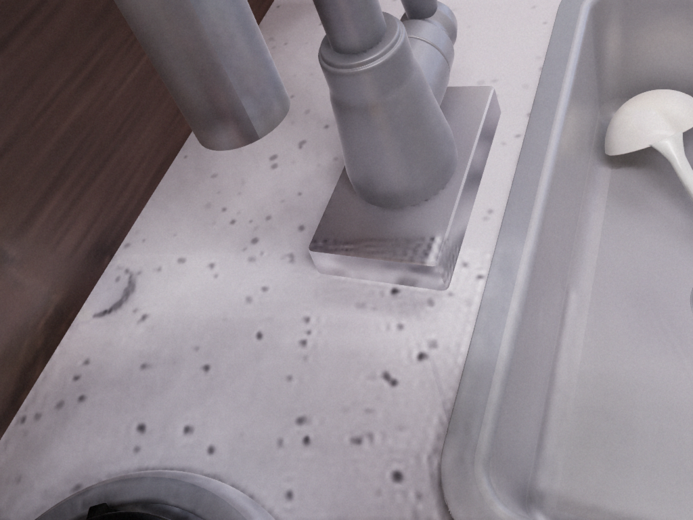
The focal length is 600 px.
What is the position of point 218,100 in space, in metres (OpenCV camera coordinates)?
(-0.021, -0.026, 0.097)

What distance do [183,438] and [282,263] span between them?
0.253 feet

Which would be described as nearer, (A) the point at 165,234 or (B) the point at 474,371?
(B) the point at 474,371

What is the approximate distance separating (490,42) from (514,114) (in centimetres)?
5.2

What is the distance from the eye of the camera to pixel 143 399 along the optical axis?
0.229 meters

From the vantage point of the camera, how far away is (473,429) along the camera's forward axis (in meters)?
0.180

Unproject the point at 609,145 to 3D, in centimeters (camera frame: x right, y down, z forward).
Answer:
(12.8, -5.5, 28.9)

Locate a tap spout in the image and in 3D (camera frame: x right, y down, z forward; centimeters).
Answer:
[211, 45], at (-2.1, -3.3, 9.0)

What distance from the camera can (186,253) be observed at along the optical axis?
0.876ft

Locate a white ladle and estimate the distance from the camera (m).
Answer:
[638,123], 0.275 m

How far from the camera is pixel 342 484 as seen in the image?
0.186 meters

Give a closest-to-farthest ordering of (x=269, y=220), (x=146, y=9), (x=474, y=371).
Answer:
(x=146, y=9) < (x=474, y=371) < (x=269, y=220)

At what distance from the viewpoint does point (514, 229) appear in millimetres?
216

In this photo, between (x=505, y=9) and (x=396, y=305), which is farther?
(x=505, y=9)

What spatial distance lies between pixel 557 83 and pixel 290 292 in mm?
142

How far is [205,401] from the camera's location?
8.64 inches

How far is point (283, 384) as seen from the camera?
213 mm

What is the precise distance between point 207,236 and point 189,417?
0.280 feet

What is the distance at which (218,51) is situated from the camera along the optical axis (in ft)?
0.300
